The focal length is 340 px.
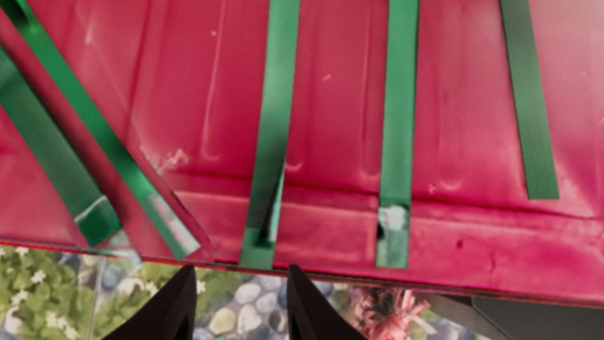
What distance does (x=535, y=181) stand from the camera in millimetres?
183

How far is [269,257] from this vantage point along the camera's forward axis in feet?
0.508

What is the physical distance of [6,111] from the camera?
0.473 feet

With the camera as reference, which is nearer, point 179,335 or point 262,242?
point 179,335

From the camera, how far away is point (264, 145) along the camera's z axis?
6.43 inches

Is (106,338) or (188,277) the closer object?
(106,338)

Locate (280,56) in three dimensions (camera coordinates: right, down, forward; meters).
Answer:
(-0.012, -0.058, 0.173)

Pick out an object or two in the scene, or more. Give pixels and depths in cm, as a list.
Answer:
- green strip (277, 132): 16.6 cm
- pink strips (398, 336): 55.1 cm

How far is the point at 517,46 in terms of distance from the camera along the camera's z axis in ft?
0.640

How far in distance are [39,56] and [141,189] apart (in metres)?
0.086

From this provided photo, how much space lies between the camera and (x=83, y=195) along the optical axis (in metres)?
0.142

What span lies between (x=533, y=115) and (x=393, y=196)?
85 mm

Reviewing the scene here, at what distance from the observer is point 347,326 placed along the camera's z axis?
0.236 ft

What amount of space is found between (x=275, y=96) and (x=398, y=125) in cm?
6.3

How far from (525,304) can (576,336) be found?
0.066 meters

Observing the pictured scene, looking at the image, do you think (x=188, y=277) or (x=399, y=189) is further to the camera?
(x=399, y=189)

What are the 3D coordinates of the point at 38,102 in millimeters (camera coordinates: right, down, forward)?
(-126, -32, 144)

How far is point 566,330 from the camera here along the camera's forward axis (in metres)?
0.435
